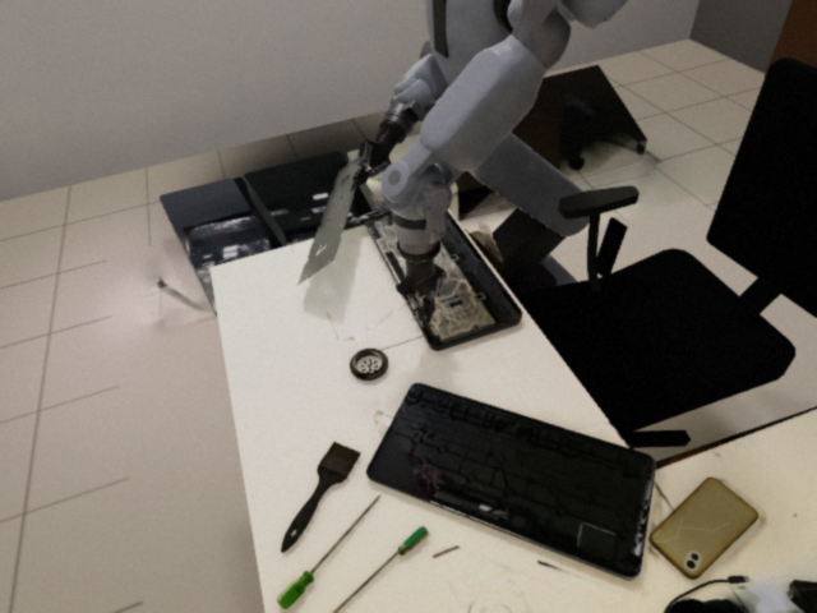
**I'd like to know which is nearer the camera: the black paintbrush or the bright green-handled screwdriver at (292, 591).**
bright green-handled screwdriver

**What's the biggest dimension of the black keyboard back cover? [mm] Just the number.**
416

